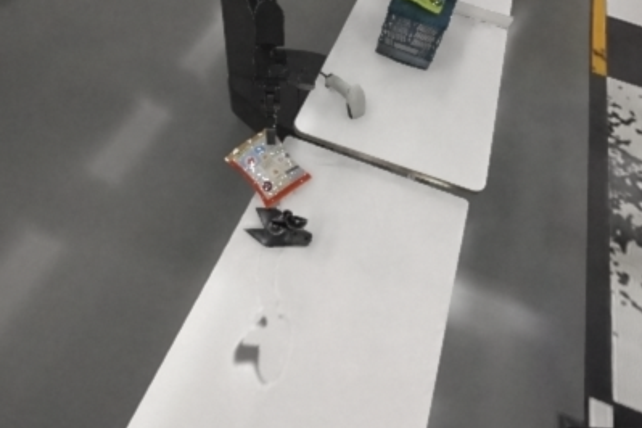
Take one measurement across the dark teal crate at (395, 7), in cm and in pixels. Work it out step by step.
Physical size ~ 19.6 cm
Edges: (387, 6), (447, 27)
Apparent size = sqrt((447 - 387)**2 + (27 - 6)**2) = 64 px
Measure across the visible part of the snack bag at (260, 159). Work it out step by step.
Physical size ~ 19.6 cm
Edges: (245, 141), (289, 192)
Apparent size = sqrt((289 - 245)**2 + (192 - 141)**2) = 67 px
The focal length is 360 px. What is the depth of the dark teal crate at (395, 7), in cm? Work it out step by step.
Depth = focal length * physical size / apparent size = 360 * 19.6 / 64 = 110.3 cm
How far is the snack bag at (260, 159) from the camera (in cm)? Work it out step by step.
Depth = focal length * physical size / apparent size = 360 * 19.6 / 67 = 105.3 cm
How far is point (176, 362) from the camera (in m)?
0.798
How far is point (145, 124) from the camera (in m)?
1.980
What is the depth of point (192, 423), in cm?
74.8
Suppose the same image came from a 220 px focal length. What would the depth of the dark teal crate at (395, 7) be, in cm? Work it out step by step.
Depth = focal length * physical size / apparent size = 220 * 19.6 / 64 = 67.4 cm
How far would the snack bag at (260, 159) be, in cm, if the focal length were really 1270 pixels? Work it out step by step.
Depth = focal length * physical size / apparent size = 1270 * 19.6 / 67 = 371.5 cm
